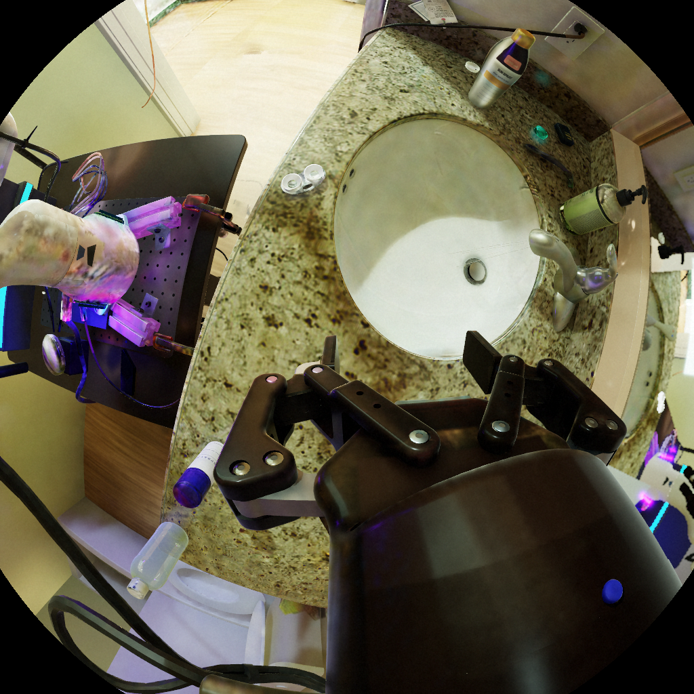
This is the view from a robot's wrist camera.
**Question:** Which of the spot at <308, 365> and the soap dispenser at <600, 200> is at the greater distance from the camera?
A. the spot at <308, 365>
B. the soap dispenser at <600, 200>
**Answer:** B. the soap dispenser at <600, 200>

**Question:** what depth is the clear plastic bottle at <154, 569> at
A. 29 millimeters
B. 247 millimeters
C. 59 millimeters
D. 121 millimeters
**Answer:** B. 247 millimeters

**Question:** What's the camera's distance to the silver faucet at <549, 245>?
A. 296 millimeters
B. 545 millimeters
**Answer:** A. 296 millimeters

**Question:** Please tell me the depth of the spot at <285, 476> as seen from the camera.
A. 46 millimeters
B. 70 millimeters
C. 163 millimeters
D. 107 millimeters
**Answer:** B. 70 millimeters

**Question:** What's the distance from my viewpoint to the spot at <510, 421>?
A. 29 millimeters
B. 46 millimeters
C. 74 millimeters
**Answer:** C. 74 millimeters

